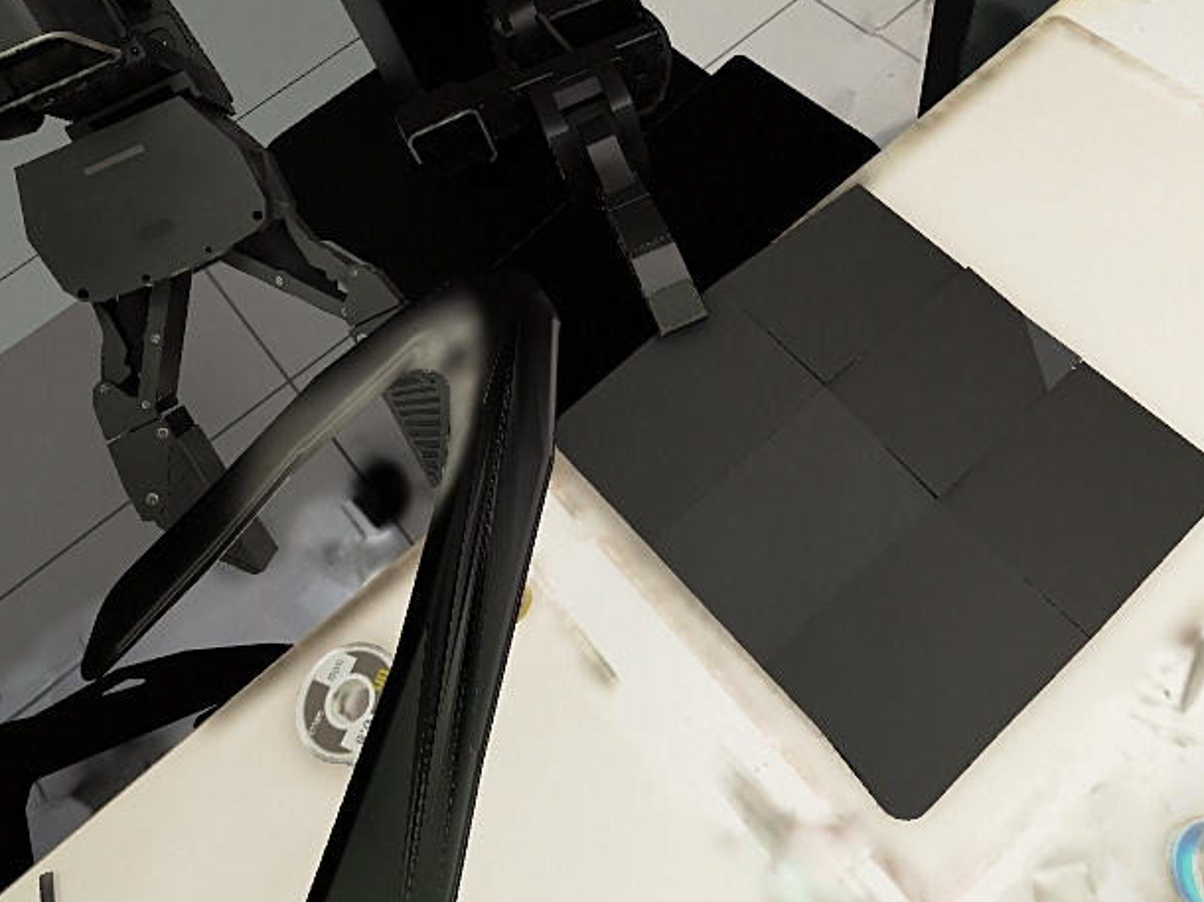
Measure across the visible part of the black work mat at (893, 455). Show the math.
Physical span ≈ 24.5 cm
Endpoints: (727, 631), (1027, 316)
Span in pixels = √((1027 − 727)² + (631 − 316)²) = 435 px
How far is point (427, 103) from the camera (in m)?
0.55
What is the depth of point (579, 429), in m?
0.49
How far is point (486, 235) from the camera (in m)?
1.20
